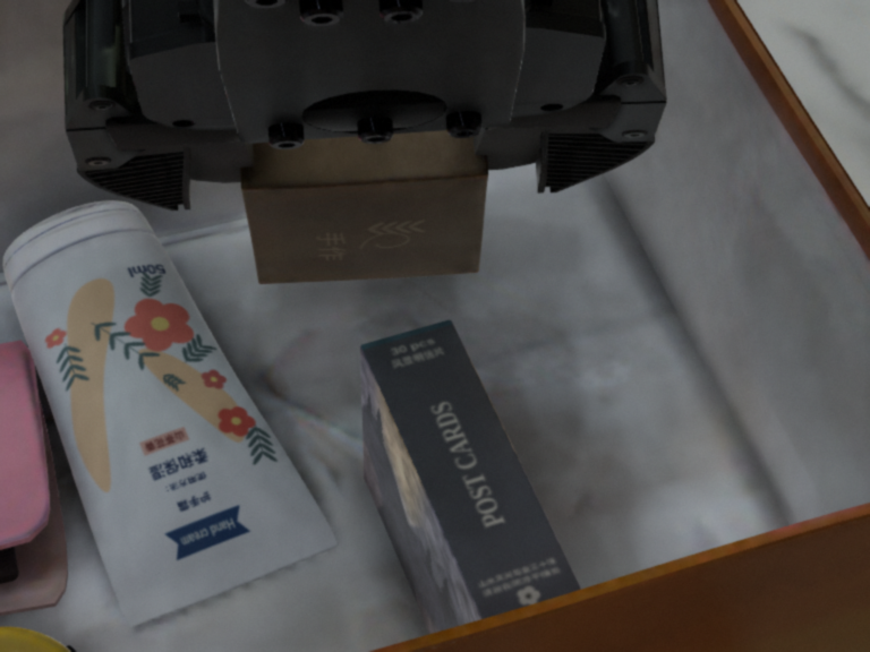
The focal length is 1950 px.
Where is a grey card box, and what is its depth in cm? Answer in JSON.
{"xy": [412, 389], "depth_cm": 45.0}
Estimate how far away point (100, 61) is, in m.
0.38
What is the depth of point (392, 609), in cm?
47.6
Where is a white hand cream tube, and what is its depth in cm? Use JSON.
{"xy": [220, 474], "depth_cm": 48.8}
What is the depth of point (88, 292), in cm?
50.1
